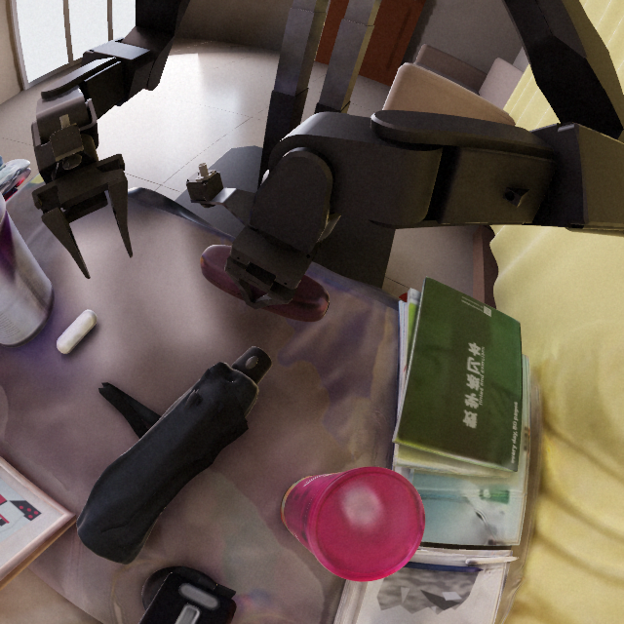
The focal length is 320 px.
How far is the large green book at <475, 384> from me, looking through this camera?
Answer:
Approximately 0.380 metres.
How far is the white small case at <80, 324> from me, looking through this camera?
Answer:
Approximately 0.324 metres.
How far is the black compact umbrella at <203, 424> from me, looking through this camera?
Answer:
Approximately 0.259 metres.
